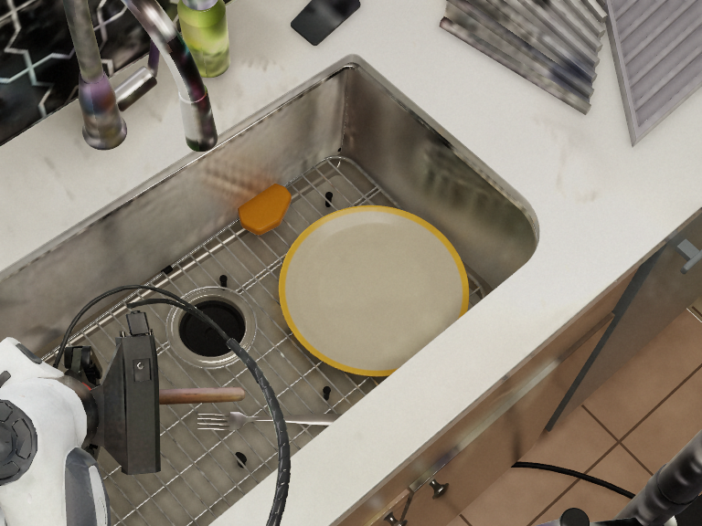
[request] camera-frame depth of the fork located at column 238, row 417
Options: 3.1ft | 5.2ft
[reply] 5.2ft
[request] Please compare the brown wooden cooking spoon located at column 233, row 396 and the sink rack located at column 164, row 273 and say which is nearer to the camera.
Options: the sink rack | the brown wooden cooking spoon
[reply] the brown wooden cooking spoon
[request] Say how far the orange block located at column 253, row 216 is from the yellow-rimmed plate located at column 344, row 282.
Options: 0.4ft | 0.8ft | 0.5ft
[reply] 0.5ft
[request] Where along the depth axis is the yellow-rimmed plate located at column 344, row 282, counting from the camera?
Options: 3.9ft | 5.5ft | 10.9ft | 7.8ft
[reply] 5.5ft
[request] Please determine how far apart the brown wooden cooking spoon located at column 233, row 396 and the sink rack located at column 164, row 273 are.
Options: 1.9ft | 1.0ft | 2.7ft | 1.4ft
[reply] 1.4ft
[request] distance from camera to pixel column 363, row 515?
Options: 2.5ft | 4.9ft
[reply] 4.9ft
